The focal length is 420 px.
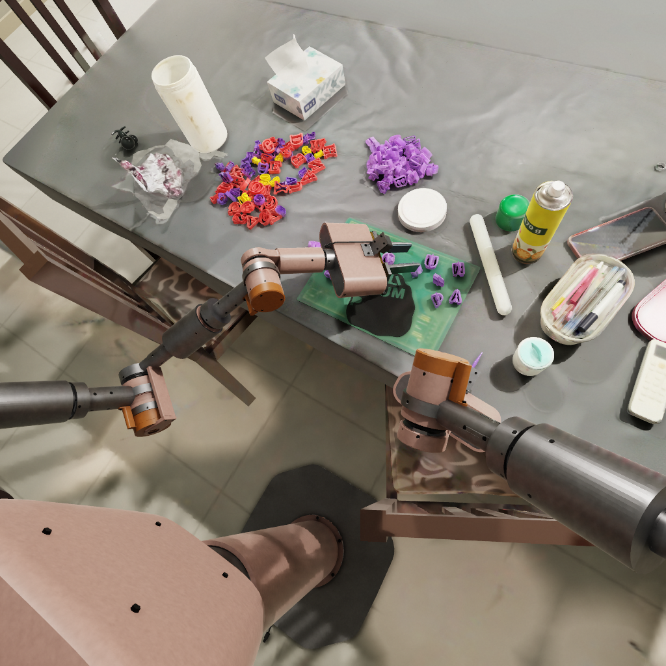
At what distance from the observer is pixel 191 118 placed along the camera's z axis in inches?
38.28

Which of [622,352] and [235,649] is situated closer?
[235,649]

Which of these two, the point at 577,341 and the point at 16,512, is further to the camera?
the point at 577,341

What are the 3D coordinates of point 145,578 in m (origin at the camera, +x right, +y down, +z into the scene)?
(-0.174, 0.228, 0.393)

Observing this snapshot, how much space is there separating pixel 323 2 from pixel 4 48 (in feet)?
2.983

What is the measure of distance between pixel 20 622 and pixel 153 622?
91 millimetres

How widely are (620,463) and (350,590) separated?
4.209 ft

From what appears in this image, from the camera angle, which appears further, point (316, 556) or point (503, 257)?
point (316, 556)

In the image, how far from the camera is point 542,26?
1045 millimetres

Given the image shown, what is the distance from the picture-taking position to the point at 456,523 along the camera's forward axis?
1.475ft

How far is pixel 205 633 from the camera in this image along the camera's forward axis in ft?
1.213

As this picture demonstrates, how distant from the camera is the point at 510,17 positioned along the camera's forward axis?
3.523 feet

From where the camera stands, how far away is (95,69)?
4.203 ft

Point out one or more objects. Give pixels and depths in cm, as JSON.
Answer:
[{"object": "tissue box", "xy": [320, 81], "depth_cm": 102.2}, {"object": "yellow spray can", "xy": [550, 216], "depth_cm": 68.3}]

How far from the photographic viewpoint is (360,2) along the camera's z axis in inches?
46.97

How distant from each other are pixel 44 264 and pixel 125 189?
47.6 centimetres

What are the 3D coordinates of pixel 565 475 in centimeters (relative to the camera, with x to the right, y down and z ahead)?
(15.2, 9.3, 27.6)

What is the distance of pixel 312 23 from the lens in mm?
1193
